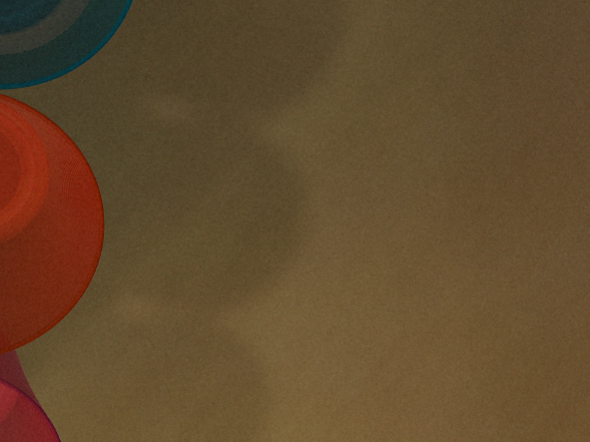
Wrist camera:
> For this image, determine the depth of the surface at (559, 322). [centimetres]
About 40.5 centimetres from the camera.
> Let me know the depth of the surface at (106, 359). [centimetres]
That's 33.9 centimetres.
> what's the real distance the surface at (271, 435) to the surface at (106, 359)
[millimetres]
About 79 millimetres, straight-line.
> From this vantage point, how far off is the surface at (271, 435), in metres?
That's 0.371 metres.
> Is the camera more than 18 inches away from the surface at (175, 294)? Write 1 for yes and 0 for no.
0
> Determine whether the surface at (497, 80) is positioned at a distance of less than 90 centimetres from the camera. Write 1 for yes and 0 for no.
1
